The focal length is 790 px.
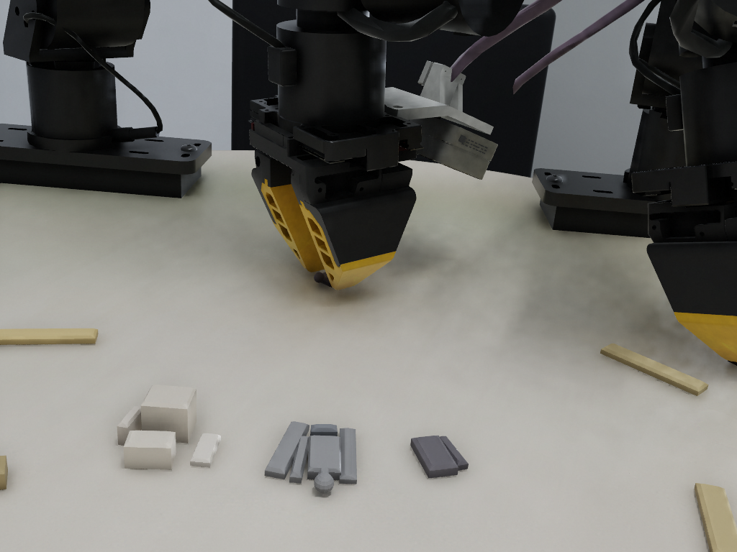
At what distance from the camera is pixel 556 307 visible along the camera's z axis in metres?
0.46

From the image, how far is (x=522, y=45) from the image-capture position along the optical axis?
100.1 centimetres

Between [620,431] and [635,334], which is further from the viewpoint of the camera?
[635,334]

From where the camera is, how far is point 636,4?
580 mm

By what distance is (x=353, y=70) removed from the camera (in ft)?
1.29

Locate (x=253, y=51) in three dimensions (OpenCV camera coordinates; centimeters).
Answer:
(-14.7, -28.9, 101.8)

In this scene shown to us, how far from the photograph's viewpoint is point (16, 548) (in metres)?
0.26

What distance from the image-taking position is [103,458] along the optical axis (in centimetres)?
30.1

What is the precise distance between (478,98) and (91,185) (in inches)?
22.82

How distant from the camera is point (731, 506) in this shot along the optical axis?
30.3cm

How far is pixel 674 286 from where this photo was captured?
1.273 ft

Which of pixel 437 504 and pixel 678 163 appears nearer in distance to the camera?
pixel 437 504

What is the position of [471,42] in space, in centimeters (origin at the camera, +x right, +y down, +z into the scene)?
(13.1, -29.5, 100.2)

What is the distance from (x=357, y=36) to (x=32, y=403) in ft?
0.74

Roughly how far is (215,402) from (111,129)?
336mm

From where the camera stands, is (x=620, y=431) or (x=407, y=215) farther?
(x=407, y=215)

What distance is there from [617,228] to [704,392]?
0.23 m
